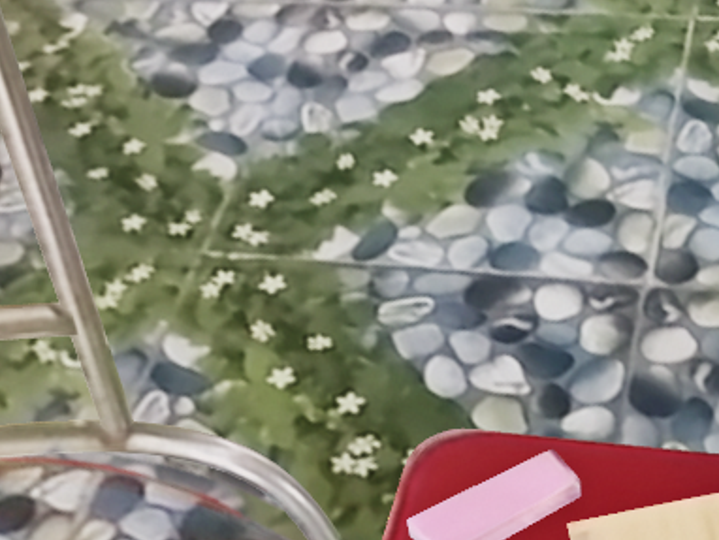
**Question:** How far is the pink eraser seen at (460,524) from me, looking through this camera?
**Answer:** Approximately 580mm

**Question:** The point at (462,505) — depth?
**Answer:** Approximately 586mm

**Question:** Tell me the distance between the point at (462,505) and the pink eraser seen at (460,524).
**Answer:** Approximately 9mm

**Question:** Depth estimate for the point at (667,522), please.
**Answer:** Approximately 572mm

